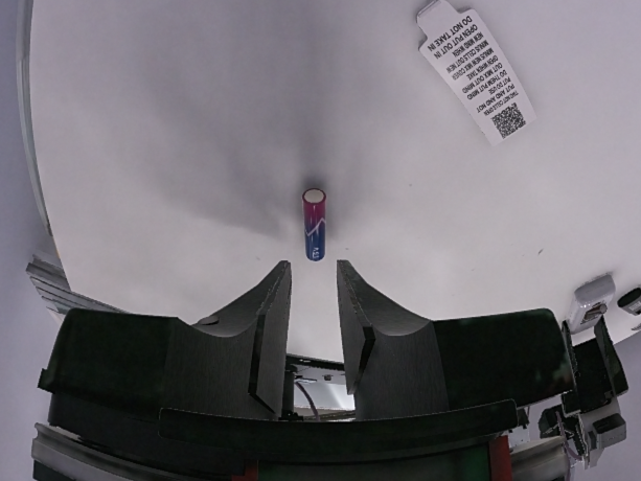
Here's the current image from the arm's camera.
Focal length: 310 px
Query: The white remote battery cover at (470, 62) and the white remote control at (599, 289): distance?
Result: approx 0.269 m
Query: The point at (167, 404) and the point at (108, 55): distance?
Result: approx 0.112 m
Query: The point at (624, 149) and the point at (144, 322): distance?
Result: approx 0.200 m
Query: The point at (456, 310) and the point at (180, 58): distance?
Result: approx 0.259 m
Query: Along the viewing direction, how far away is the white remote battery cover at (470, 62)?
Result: Around 0.082 m.
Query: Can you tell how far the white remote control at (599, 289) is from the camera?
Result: It's about 0.205 m away.
